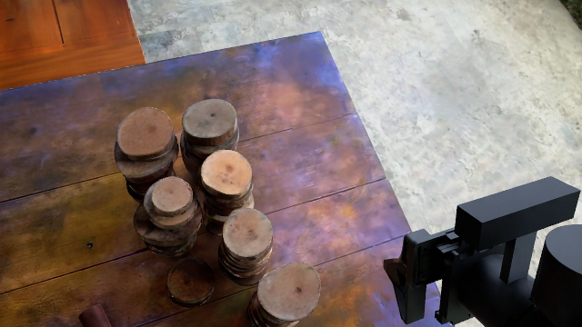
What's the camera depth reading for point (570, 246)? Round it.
25 centimeters

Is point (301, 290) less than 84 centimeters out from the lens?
Yes

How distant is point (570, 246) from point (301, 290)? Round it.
28 centimeters

